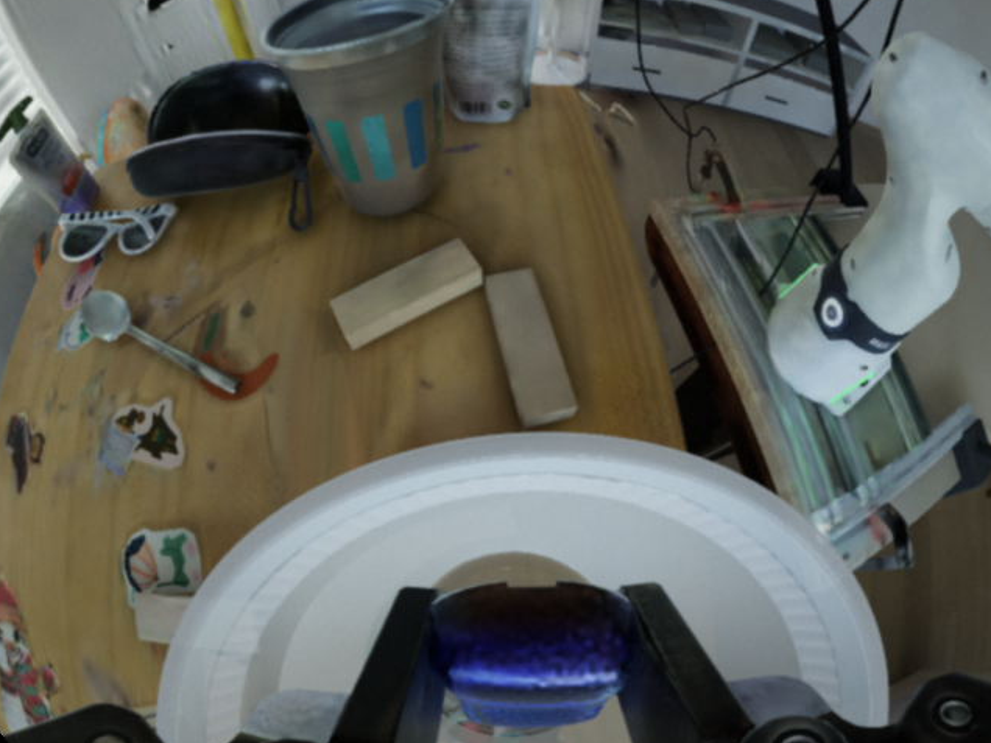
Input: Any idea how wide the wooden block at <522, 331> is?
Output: approximately 0.026 metres
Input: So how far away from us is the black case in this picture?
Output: approximately 0.280 metres
